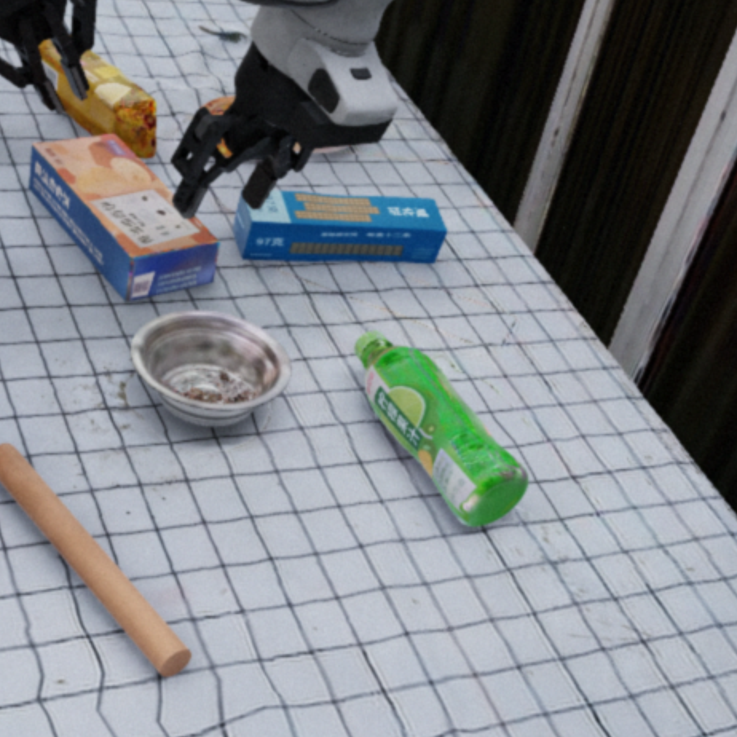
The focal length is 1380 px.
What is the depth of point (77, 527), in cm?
100.8
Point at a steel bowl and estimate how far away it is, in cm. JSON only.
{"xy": [265, 361], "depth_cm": 119.0}
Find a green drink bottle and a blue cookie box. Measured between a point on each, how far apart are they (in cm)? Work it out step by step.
Green drink bottle: pixel (425, 413), depth ≈ 115.5 cm
Blue cookie box: pixel (377, 227), depth ≈ 135.7 cm
Offset across the image ≈ 20.9 cm
Depth offset = 135.7 - 115.5 = 20.2 cm
Straight-line distance = √(offset across the image² + depth offset²) = √(20.9² + 20.2²) = 29.1 cm
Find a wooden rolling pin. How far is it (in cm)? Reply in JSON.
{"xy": [99, 583], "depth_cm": 98.0}
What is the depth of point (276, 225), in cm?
132.0
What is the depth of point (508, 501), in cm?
114.3
